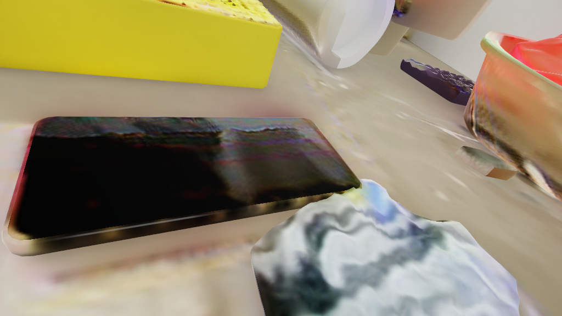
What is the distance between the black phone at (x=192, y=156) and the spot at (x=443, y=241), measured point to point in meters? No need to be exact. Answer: 0.14 meters
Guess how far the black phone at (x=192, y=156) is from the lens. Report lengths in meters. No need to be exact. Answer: 0.14 meters
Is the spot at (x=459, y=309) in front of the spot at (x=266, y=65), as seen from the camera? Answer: yes
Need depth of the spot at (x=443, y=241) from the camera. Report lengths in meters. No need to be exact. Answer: 0.15 meters
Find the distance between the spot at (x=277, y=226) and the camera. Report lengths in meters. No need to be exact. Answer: 0.12 meters
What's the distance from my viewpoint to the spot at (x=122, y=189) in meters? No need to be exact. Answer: 0.11 meters
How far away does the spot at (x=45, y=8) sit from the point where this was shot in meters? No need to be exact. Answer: 0.15 meters
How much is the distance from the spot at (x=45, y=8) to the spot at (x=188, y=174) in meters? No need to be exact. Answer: 0.13 meters
